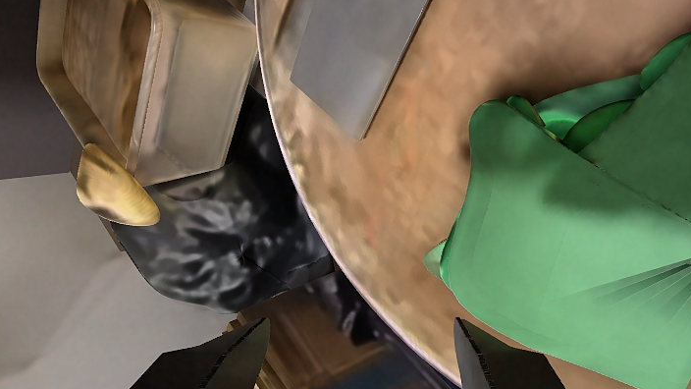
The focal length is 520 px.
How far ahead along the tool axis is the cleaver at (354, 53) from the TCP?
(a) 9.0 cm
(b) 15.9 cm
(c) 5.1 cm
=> (b) 15.9 cm
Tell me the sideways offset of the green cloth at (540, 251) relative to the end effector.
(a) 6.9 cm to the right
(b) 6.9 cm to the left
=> (a) 6.9 cm to the right
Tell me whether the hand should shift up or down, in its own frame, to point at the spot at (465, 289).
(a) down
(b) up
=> (a) down
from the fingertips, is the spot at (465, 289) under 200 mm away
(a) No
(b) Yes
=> (b) Yes
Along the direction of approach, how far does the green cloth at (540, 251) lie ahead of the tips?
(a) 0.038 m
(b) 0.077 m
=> (b) 0.077 m
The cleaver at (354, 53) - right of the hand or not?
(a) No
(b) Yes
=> (a) No
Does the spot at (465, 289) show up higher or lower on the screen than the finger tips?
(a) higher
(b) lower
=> (a) higher
